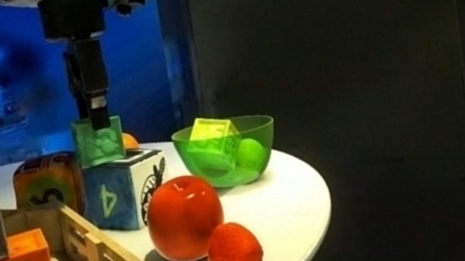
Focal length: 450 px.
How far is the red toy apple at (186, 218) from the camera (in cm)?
42.7
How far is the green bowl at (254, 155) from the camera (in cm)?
63.3
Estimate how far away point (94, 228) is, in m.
0.396
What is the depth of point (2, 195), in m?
0.776
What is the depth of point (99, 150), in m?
0.536
